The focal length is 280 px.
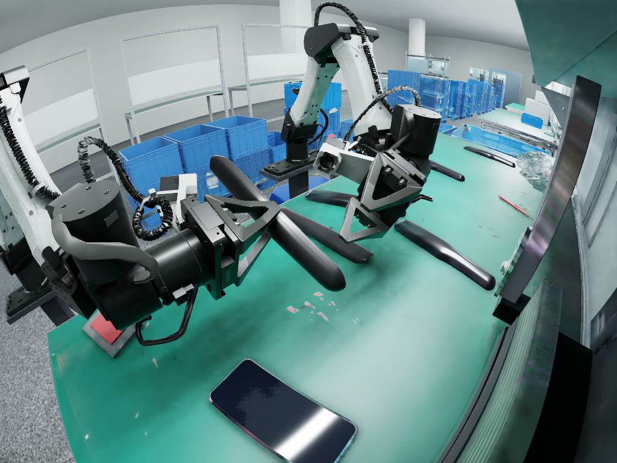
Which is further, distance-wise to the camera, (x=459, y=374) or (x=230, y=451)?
(x=459, y=374)

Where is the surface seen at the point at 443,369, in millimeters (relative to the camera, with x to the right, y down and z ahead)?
(168, 172, 286)

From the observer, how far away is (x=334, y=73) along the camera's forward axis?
0.520 meters

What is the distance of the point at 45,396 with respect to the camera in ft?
2.754

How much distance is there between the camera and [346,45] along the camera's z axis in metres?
0.390

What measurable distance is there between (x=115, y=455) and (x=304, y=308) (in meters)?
0.324

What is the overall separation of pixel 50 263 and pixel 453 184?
0.845 m

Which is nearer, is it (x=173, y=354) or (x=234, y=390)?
(x=234, y=390)

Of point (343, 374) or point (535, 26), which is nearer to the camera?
point (535, 26)

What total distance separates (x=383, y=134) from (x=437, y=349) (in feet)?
1.194

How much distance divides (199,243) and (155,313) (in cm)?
22.1

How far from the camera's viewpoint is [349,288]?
1.342ft

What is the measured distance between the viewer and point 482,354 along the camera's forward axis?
11.55 inches

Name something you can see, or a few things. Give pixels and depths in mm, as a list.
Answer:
- black handle [325, 195]: 615 mm
- dark phone [260, 406]: 254 mm

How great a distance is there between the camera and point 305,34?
45.3cm

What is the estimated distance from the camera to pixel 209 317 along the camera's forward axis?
0.366m

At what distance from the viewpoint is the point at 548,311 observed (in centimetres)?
19.9

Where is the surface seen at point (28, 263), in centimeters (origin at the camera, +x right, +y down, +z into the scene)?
(-52.4, 6.0, 32.3)
